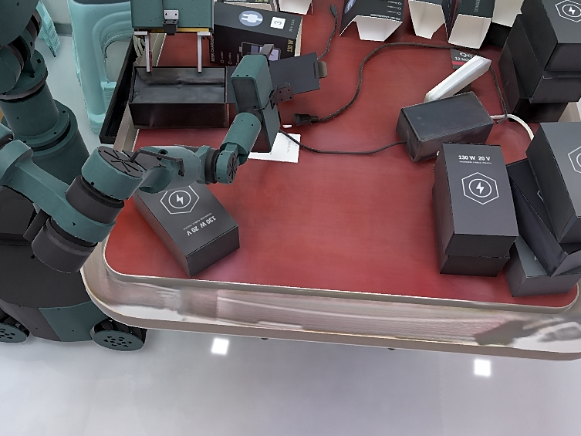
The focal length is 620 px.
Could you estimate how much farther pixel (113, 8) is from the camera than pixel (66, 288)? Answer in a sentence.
In this image, pixel (113, 8) is behind pixel (66, 288) by roughly 26 centimeters.

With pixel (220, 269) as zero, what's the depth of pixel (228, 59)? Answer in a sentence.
Pixel (228, 59) sits deeper in the scene than pixel (220, 269), by 25 centimeters.

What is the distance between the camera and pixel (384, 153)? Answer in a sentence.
From the lens, pixel (384, 153) is about 122 centimeters away.

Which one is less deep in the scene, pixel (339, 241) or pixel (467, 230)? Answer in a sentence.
Weighing pixel (339, 241) against pixel (467, 230) for camera distance, the nearer is pixel (467, 230).

